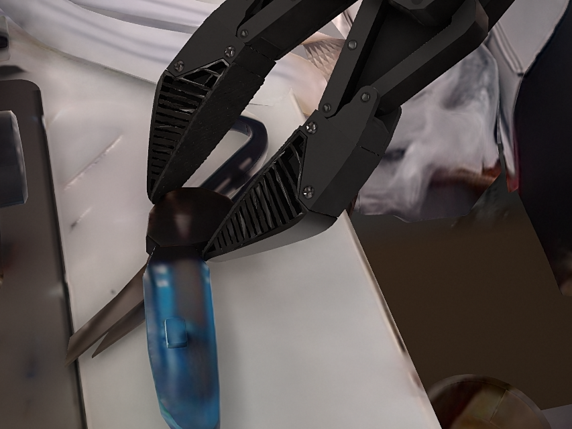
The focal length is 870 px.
Say which is nearer to the lens: the spot at pixel (533, 162) or the spot at pixel (24, 333).
=> The spot at pixel (24, 333)
Estimate the distance from the camera to the spot at pixel (298, 238). No need to be exact.
=> Approx. 35 cm
How far off is the black scissors near (111, 317) from the spot at pixel (371, 210)? No need to be exact.
=> Approx. 39 cm
What's the distance from my viewpoint to the black scissors near (111, 317)? No need to be exact.
=> Approx. 37 cm
Quick one: depth of the spot at pixel (1, 262)? No need to be exact.
=> Approx. 39 cm
between the spot at pixel (407, 0) and the spot at pixel (431, 369) which is further from camera
=> The spot at pixel (431, 369)
Depth to the spot at pixel (371, 210), please. No need to be exact.
=> Approx. 73 cm
